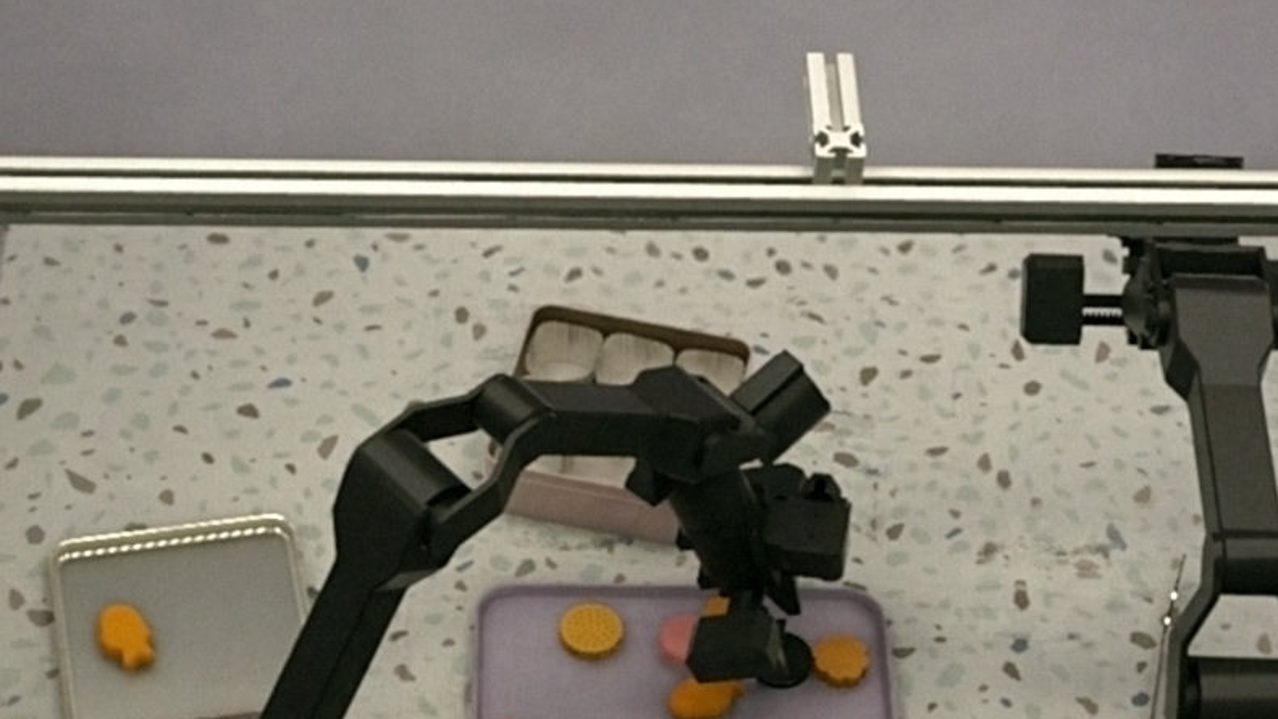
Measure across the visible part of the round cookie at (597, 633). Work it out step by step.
Actual size ≈ 4.6 cm
Opposite edges: (559, 633), (622, 633)
Size in the image = 622 - 559 = 63 px
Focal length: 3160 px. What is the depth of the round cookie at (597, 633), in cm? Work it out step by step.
Depth = focal length * actual size / size in the image = 3160 * 4.6 / 63 = 230.7 cm
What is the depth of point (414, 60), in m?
2.564
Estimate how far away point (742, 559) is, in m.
2.209
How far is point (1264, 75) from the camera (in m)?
2.611
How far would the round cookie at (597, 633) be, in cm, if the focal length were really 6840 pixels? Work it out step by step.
Depth = focal length * actual size / size in the image = 6840 * 4.6 / 63 = 499.4 cm
